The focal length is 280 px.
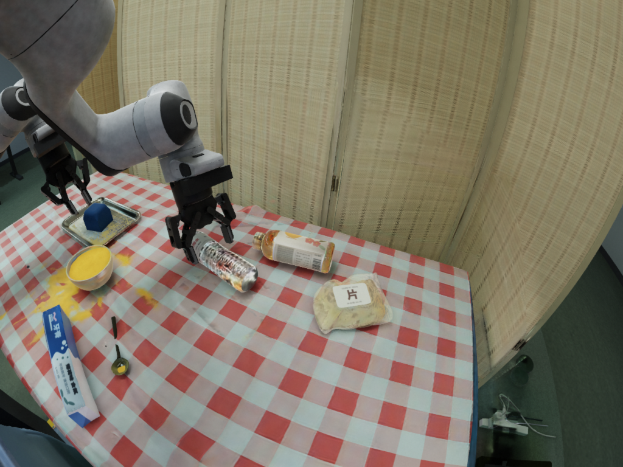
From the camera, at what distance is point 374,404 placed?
1.188 feet

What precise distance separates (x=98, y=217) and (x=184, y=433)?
1.903ft

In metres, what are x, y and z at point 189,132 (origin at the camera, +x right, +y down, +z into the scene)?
(-0.182, -0.150, 0.372)

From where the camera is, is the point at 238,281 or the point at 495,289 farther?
the point at 495,289

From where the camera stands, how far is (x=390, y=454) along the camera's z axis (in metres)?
0.29

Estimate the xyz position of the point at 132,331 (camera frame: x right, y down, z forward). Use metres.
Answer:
(-0.316, 0.172, 0.403)

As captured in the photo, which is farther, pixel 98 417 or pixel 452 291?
pixel 452 291

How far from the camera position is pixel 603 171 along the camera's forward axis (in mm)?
480

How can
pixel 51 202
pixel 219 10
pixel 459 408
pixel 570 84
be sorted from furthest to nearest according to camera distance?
1. pixel 51 202
2. pixel 219 10
3. pixel 570 84
4. pixel 459 408

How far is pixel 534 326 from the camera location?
0.79 metres

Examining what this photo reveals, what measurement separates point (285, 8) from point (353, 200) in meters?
0.55

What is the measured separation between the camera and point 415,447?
0.30 metres

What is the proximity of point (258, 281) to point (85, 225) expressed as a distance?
0.53 metres

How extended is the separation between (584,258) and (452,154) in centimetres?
58.3

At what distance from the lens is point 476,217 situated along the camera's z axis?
2.727ft

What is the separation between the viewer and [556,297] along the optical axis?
2.321 feet

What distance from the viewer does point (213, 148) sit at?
0.94 meters

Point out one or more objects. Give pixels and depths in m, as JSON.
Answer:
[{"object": "water bottle", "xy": [222, 266], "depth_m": 0.506}, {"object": "blue toy block", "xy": [93, 215], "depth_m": 0.576}, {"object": "white power strip", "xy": [502, 424], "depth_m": 0.866}, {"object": "toothpaste box", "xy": [84, 402], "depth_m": 0.247}, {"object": "drink bottle", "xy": [272, 242], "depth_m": 0.565}]
